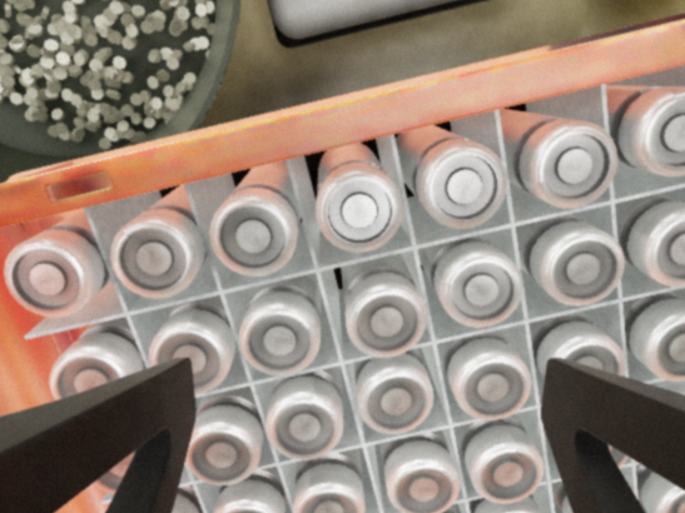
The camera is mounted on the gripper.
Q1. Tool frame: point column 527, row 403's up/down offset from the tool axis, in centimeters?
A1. 8.2 centimeters down

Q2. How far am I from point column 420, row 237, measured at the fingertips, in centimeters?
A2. 11.5 centimeters

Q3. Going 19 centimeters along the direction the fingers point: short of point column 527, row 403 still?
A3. no

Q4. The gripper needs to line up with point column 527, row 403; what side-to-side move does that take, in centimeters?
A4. 7.8 centimeters right

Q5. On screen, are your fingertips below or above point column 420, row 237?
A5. below

